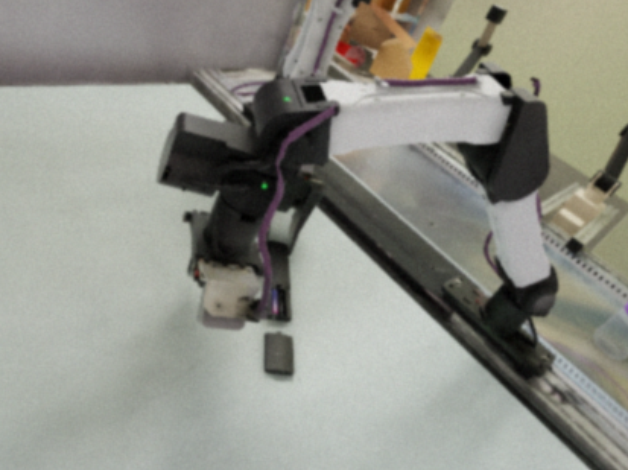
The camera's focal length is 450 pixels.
closer to camera (the water bottle at <622, 338> vs the point at <575, 454>): The point at <575, 454>
camera distance the point at <499, 342> minus the point at <215, 312>: 0.307 meters
est. distance the water bottle at <622, 338> to the point at <215, 312>: 0.755 meters
measured depth of the point at <428, 131>: 0.437 meters
the point at <301, 134> depth value: 0.384 meters
range to the point at <420, 134>: 0.438 meters
the point at <376, 133> depth from viewpoint: 0.425 meters
the point at <420, 134> to the point at <301, 134> dist: 0.128 meters
